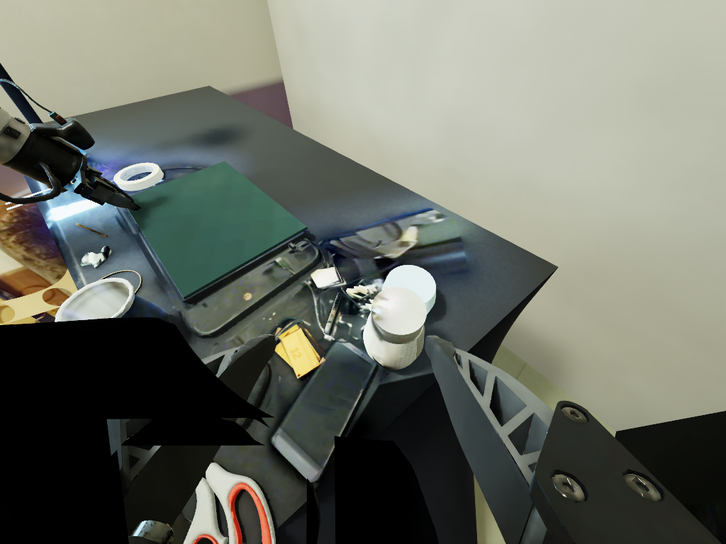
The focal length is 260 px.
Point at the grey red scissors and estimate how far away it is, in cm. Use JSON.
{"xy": [222, 483], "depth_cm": 28.0}
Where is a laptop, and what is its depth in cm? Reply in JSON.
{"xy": [179, 230], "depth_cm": 50.2}
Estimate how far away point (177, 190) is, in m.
0.587
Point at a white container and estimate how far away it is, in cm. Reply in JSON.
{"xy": [395, 336], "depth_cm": 29.1}
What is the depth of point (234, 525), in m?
0.259
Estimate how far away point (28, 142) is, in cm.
38.3
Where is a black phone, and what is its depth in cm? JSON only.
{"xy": [301, 433], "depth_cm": 31.1}
